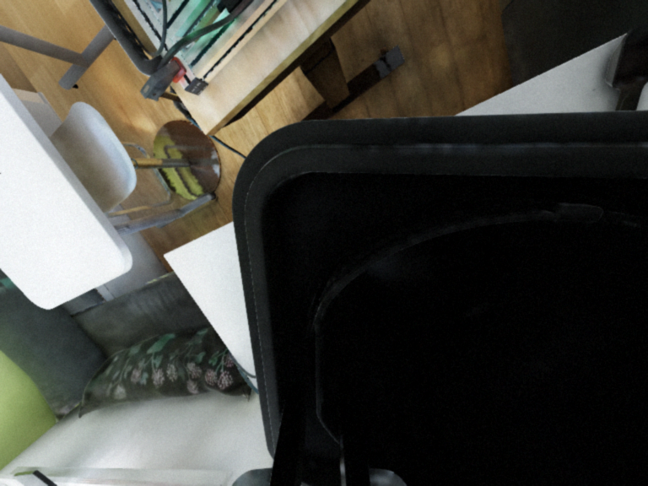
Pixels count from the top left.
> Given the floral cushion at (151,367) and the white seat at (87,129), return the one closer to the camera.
the white seat
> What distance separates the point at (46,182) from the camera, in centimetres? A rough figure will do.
75 cm
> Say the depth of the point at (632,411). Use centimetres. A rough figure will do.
9 cm
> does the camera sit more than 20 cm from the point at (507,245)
no
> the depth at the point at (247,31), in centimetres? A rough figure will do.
42 cm
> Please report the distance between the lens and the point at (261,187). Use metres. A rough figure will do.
0.06 m
